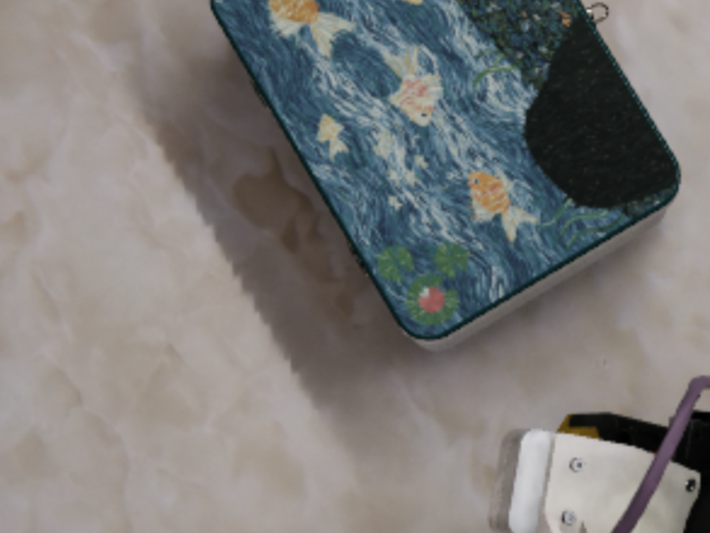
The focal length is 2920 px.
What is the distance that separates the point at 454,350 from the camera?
1233mm

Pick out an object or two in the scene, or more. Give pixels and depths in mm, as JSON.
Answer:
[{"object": "tin box", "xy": [340, 37], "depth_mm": 1177}]

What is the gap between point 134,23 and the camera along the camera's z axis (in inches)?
49.66

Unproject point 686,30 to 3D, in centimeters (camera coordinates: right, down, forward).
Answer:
(14.2, -10.1, 124.3)

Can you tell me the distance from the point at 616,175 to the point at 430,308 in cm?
9.1

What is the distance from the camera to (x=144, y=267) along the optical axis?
1.248 meters

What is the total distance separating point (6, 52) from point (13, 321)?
11.6cm

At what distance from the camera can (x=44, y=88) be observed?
1.261m

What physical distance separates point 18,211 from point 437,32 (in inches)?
8.13

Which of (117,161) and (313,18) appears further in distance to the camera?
(117,161)

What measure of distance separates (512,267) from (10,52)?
9.92 inches

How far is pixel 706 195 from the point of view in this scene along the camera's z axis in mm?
1233

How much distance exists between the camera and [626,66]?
4.078 ft

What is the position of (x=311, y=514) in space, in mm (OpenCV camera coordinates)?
(-18, 104, 1229)

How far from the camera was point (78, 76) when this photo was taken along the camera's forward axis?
1.260 m

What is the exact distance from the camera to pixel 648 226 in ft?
4.003
